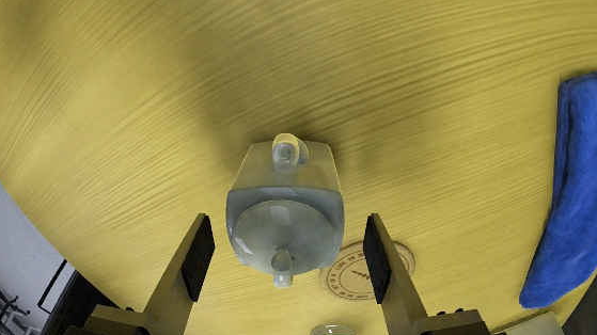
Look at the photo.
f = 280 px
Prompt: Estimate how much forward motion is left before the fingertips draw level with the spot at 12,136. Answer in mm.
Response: about 57 mm

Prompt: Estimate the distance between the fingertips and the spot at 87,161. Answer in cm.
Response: about 19.0 cm

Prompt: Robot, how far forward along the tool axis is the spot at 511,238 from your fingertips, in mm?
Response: about 65 mm

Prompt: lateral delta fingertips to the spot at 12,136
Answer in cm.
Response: left 28.4 cm

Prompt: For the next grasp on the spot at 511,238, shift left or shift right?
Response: right

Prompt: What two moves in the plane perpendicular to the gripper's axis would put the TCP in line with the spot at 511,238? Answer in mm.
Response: right 242 mm; down 66 mm

